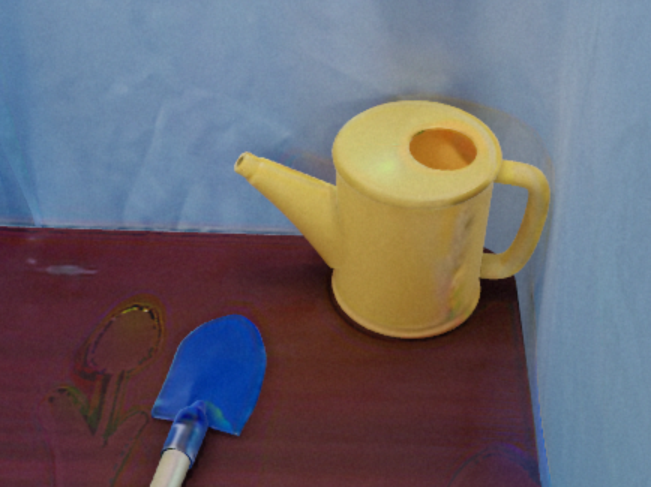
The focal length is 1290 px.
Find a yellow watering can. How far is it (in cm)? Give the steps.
Pixel: (390, 285)
Endpoints: (324, 260), (491, 130)
Apparent size = sqrt((491 - 324)**2 + (260 - 130)**2) = 212 px
Actual size ~ 13.3 cm
Depth = focal length * actual size / apparent size = 1290 * 13.3 / 212 = 80.9 cm
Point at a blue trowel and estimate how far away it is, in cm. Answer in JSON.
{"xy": [224, 393], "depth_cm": 78.4}
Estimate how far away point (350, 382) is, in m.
0.792
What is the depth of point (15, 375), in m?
0.801
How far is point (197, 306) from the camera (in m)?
0.844
